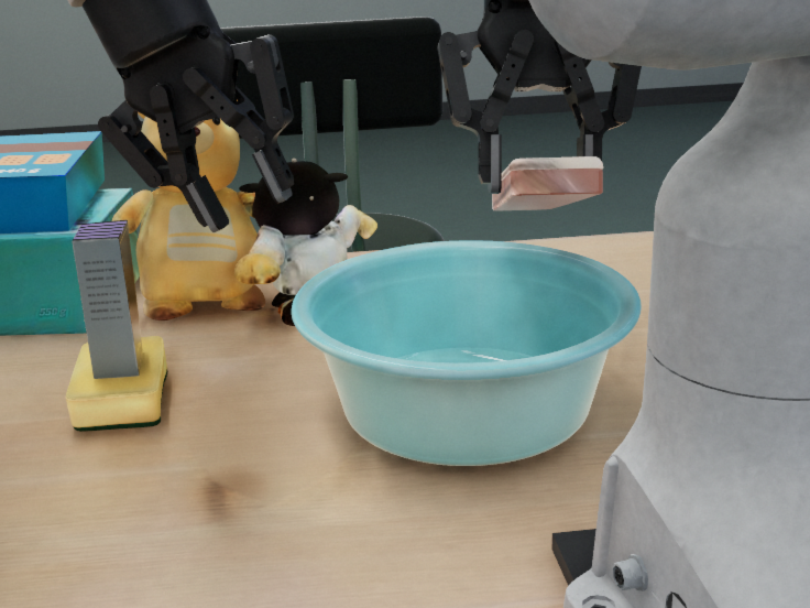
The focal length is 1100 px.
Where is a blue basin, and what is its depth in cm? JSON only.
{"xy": [494, 324], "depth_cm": 85.5}
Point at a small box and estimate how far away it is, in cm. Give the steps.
Location: (106, 313)
Edges: (98, 222), (117, 377)
Apparent size = sqrt((117 - 98)^2 + (377 - 222)^2) = 156 px
Actual size ≈ 11.2 cm
Depth = focal length * actual size / apparent size = 1100 * 11.2 / 156 = 79.0 cm
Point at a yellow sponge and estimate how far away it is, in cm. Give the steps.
Location: (99, 412)
Edges: (68, 387), (164, 380)
Apparent size = sqrt((164 - 68)^2 + (387 - 380)^2) = 96 px
Actual size ≈ 7.3 cm
Depth = focal length * actual size / apparent size = 1100 * 7.3 / 96 = 83.6 cm
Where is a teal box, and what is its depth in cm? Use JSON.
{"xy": [6, 307], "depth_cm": 93.7}
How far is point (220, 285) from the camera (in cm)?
95.5
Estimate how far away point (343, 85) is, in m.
1.398
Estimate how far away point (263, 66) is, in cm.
71.2
